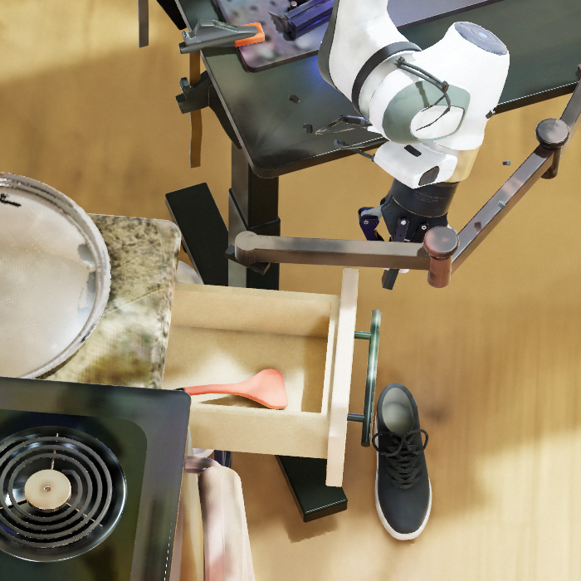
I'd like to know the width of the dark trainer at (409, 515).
0.07 meters.
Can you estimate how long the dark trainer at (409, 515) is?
0.24 meters.
